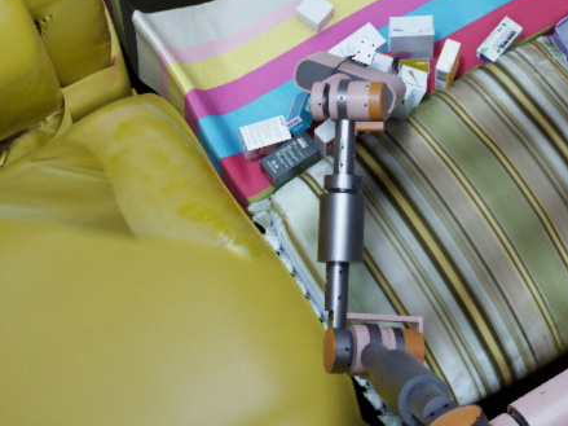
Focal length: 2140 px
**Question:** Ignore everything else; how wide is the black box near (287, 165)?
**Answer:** 0.05 m

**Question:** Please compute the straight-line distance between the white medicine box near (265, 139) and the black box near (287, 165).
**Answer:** 0.05 m

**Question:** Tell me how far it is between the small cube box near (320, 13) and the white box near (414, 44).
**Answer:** 0.16 m

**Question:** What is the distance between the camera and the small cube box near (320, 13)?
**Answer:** 3.21 m

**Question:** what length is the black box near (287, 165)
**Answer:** 0.09 m

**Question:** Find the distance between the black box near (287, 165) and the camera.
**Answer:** 3.11 m

